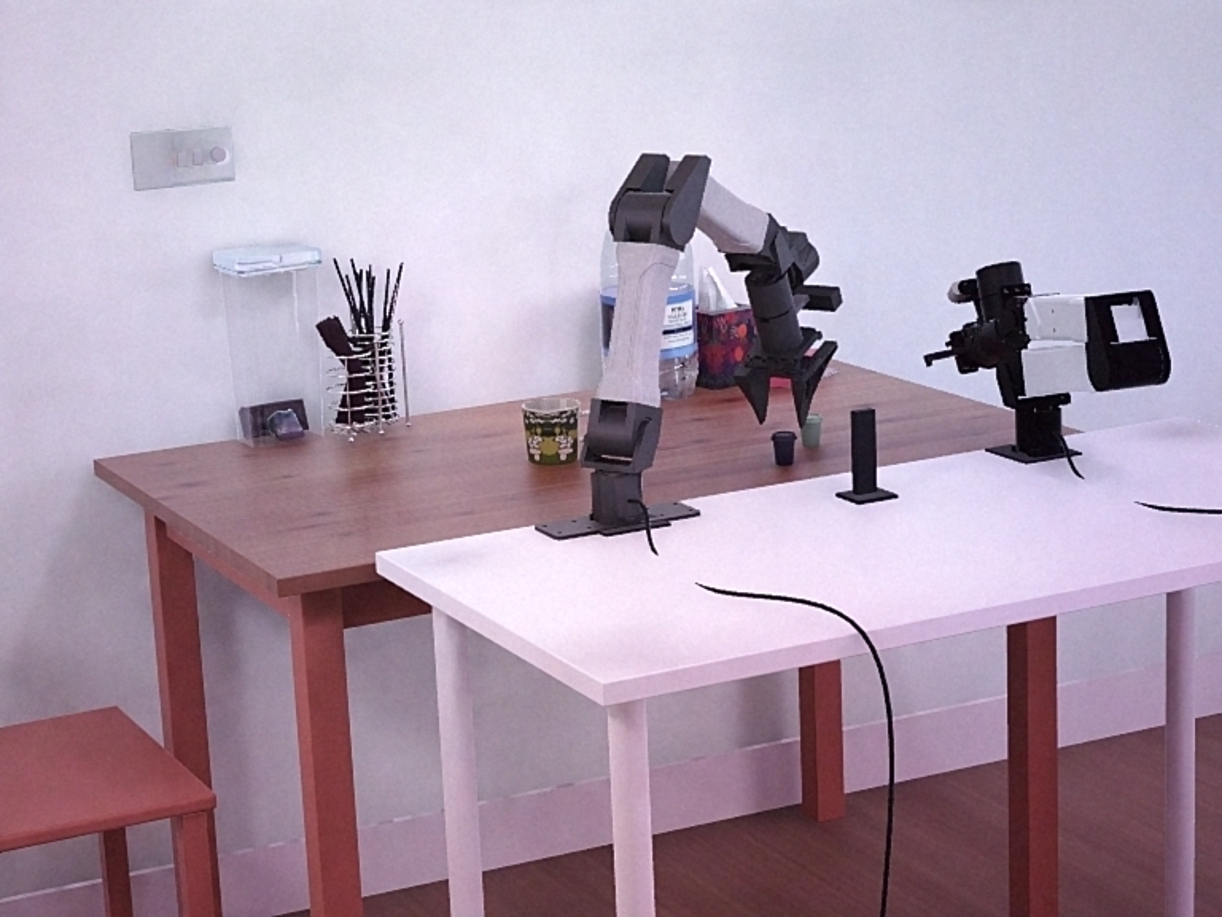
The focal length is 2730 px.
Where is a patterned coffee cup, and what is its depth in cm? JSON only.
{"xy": [559, 421], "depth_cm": 369.7}
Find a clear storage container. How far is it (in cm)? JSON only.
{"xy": [269, 395], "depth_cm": 388.8}
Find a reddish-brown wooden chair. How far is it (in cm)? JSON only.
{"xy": [81, 755], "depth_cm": 355.4}
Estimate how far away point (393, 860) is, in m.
4.208
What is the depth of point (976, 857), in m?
4.245
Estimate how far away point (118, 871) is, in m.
3.765
